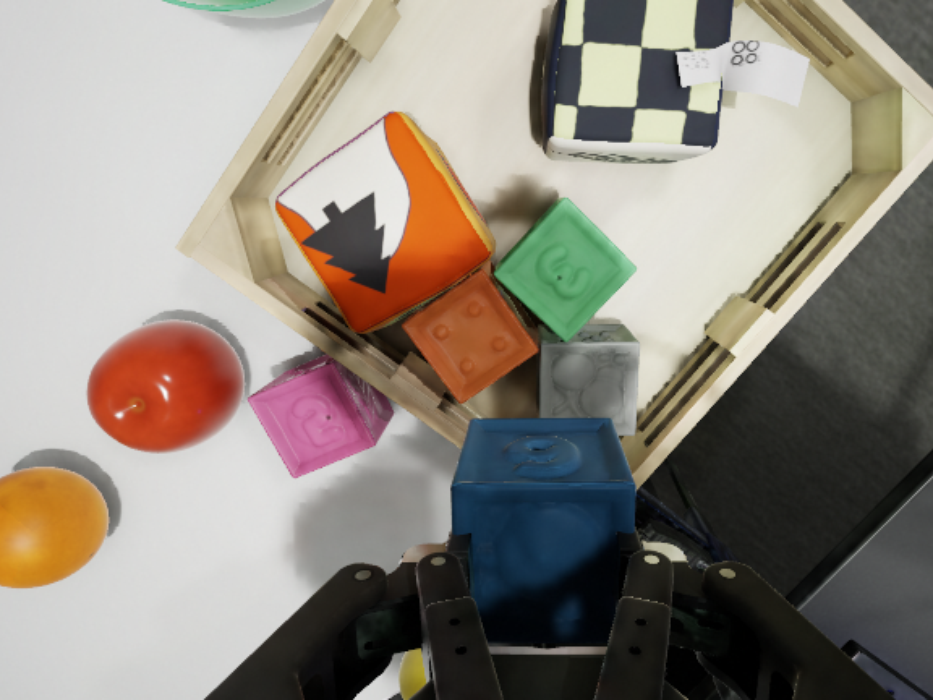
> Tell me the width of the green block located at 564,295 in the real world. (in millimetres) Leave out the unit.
56
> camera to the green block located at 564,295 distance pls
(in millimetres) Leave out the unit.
319
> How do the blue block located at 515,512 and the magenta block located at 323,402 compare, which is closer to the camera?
blue block
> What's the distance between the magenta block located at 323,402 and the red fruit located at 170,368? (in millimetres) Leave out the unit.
80
